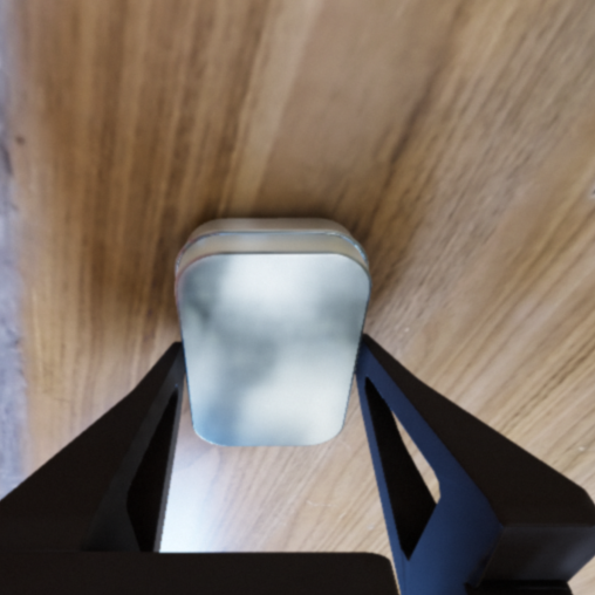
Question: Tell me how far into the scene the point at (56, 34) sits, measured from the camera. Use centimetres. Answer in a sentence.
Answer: The point at (56, 34) appears at a camera distance of 8.7 centimetres.

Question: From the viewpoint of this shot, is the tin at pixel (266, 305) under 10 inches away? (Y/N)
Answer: Y.

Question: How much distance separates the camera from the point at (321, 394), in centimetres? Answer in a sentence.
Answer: From the lens, the point at (321, 394) is about 15.3 centimetres away.

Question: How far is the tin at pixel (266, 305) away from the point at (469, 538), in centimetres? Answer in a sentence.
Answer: The actual distance between the tin at pixel (266, 305) and the point at (469, 538) is close to 7.1 centimetres.

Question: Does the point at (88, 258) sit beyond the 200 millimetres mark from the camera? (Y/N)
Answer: N.

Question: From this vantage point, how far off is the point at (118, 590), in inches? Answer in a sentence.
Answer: The point at (118, 590) lies at roughly 2.6 inches from the camera.

